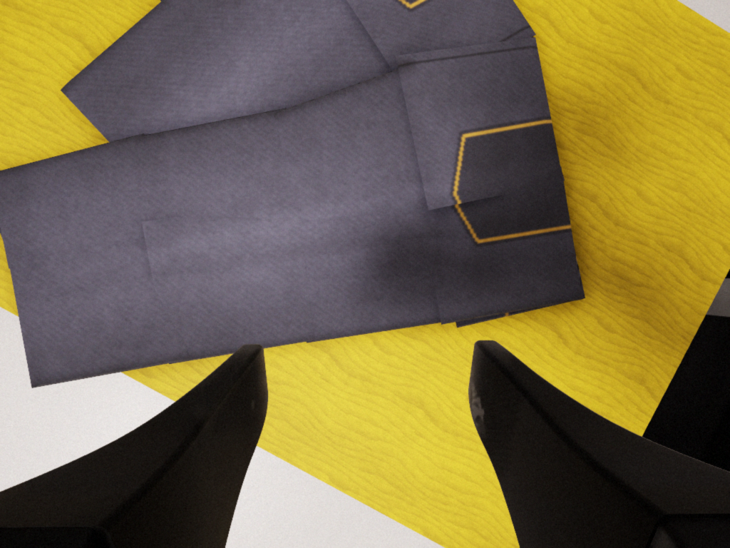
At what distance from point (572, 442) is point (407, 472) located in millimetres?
188

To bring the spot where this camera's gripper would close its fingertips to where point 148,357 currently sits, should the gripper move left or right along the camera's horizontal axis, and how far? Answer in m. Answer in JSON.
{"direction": "left", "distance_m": 0.118}

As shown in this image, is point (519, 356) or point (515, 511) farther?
point (519, 356)

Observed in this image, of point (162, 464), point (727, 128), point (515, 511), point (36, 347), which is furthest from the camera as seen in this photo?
point (727, 128)

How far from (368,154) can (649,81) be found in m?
0.18

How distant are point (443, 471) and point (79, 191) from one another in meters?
0.26

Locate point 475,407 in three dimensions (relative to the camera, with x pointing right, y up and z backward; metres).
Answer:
(0.031, -0.038, -0.113)

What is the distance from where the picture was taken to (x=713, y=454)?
588 millimetres

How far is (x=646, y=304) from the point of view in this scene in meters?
0.24

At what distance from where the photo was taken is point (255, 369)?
0.10m

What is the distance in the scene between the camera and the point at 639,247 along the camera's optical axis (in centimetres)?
24.4

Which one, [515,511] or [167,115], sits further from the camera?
[167,115]

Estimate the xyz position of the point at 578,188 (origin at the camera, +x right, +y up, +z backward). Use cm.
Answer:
(12.9, 5.2, -24.3)

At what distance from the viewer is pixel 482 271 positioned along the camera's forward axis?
0.750 feet

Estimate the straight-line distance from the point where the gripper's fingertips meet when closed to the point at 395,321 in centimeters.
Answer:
11.1

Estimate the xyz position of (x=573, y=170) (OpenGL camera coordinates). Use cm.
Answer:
(12.6, 6.2, -24.3)

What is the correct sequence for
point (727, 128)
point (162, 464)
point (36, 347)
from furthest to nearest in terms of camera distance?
point (727, 128) → point (36, 347) → point (162, 464)

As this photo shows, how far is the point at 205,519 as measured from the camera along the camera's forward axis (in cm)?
7.7

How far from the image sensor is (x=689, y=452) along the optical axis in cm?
60.5

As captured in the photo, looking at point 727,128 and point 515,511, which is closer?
point 515,511

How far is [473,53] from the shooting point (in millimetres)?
223

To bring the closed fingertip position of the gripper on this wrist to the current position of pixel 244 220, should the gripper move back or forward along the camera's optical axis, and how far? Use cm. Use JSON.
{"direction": "forward", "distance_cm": 9.8}

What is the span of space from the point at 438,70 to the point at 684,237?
0.18 m

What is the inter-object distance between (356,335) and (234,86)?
0.508ft

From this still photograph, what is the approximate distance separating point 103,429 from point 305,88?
291mm

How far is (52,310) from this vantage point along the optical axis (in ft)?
0.71

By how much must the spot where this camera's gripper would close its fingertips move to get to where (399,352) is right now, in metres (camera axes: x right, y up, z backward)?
(0.019, -0.020, -0.115)
